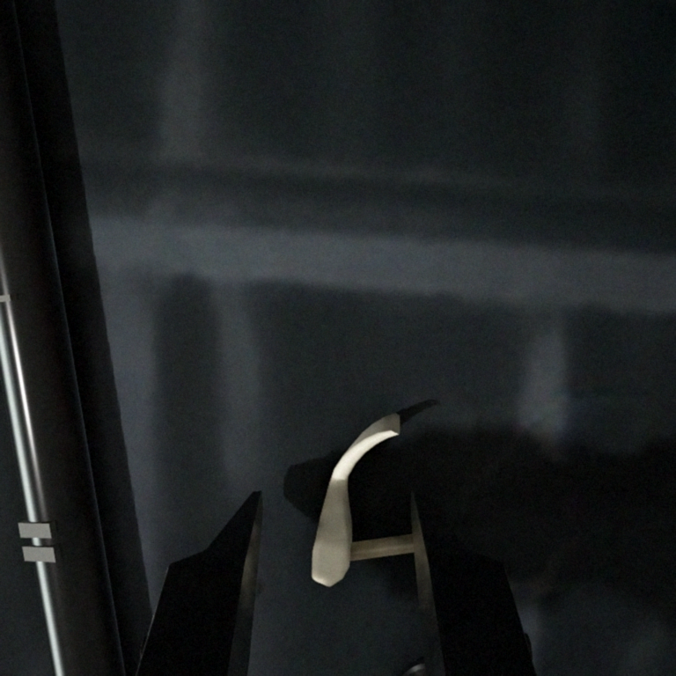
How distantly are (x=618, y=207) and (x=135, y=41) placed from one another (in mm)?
107

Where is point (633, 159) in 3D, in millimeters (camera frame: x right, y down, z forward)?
(62, -38, 170)

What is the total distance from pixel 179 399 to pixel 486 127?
0.087 m

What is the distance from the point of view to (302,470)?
0.580ft

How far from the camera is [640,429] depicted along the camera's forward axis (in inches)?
6.93

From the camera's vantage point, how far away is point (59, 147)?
169 mm

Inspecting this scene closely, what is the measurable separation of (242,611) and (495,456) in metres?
0.071

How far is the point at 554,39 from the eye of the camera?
167 mm

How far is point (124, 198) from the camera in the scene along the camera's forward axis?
17.0 cm

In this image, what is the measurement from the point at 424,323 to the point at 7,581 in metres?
0.109

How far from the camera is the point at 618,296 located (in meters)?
0.173

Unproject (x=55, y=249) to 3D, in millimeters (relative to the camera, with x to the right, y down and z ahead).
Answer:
(-58, -18, 165)

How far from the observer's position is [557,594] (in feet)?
0.591

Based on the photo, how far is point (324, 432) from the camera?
0.577 feet
